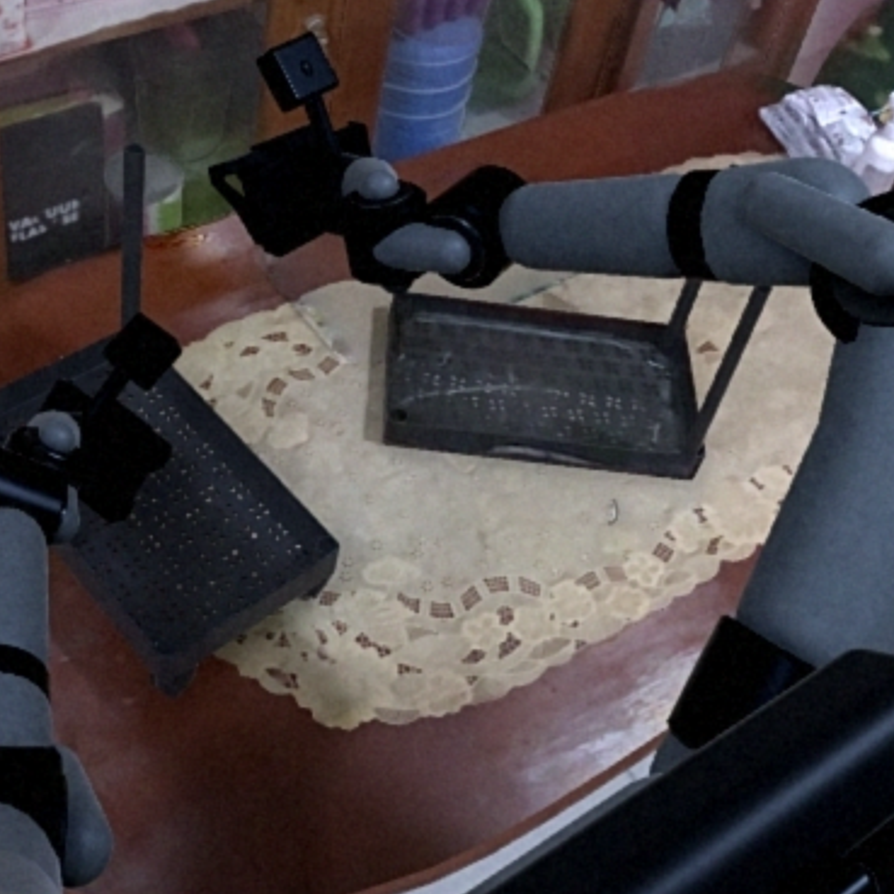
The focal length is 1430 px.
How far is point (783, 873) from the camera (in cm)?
36.8
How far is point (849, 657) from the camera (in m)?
0.428
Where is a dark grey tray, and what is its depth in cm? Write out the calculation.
Location: (609, 403)
Endpoints: (385, 367), (697, 403)
Size in pixels = √((697 - 385)² + (403 - 367)²) = 314 px
Actual size ≈ 29.1 cm
Depth = focal length × actual size / size in pixels = 1430 × 29.1 / 314 = 132.5 cm
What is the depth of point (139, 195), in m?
1.102
